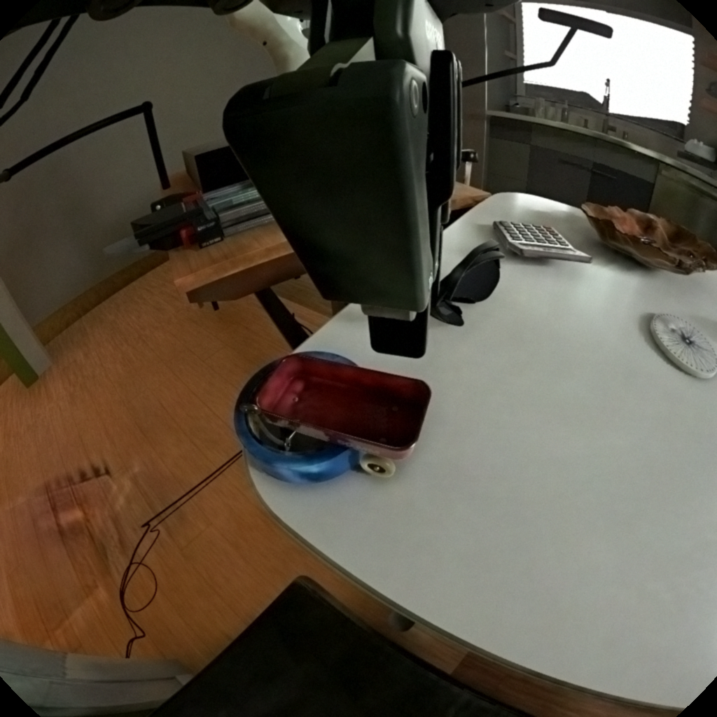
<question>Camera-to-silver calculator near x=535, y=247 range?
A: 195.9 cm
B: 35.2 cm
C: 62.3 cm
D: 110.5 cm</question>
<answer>B</answer>
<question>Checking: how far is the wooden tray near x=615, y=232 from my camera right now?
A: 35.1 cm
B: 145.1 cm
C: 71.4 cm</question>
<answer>A</answer>
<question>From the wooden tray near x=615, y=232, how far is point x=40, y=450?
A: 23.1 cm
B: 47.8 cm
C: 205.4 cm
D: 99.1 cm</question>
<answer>C</answer>
